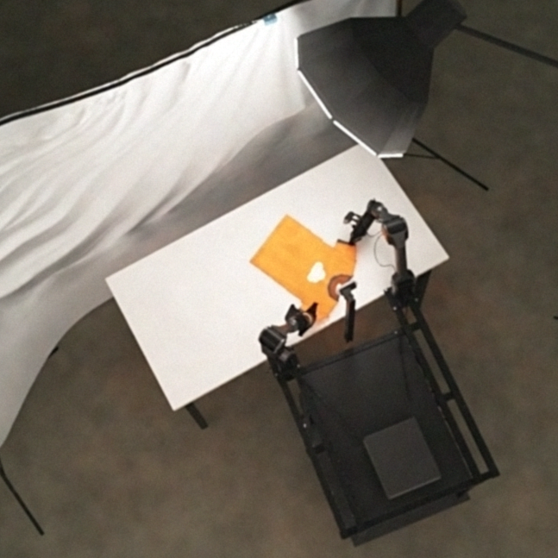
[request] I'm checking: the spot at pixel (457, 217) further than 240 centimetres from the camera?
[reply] Yep
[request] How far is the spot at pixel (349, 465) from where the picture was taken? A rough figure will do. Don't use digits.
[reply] Three hundred fifty centimetres
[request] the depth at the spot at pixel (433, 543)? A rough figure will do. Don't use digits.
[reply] Four hundred six centimetres
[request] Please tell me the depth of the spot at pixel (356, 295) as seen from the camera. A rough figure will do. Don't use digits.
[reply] Three hundred seventy-six centimetres
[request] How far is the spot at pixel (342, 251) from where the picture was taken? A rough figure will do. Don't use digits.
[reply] Three hundred eighty-three centimetres
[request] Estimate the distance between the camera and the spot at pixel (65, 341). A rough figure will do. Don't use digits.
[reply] Four hundred fifty-four centimetres
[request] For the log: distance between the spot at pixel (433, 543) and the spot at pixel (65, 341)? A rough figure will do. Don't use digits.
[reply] Two hundred eighteen centimetres
